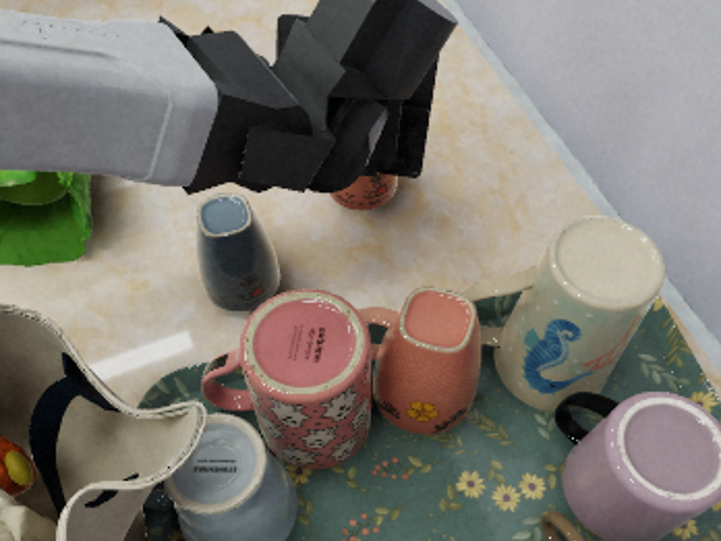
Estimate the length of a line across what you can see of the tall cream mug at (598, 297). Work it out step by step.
Physical span ≈ 15.4 cm
Edges: (495, 364), (662, 256)
Apparent span = √((662 - 495)² + (364 - 256)²) = 199 px
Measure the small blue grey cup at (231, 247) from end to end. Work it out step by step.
Physical span ≈ 10.2 cm
Edges: (213, 193), (251, 308)
Apparent span = √((251 - 213)² + (308 - 193)²) = 121 px
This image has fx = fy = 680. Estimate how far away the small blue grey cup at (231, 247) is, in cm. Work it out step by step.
Depth = focal length · physical span / apparent span = 680 · 10.2 / 121 = 57.3 cm
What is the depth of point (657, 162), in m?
0.590
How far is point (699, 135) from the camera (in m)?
0.537
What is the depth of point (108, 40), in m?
0.293
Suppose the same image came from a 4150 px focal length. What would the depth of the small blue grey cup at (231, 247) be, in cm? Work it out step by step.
Depth = focal length · physical span / apparent span = 4150 · 10.2 / 121 = 349.8 cm
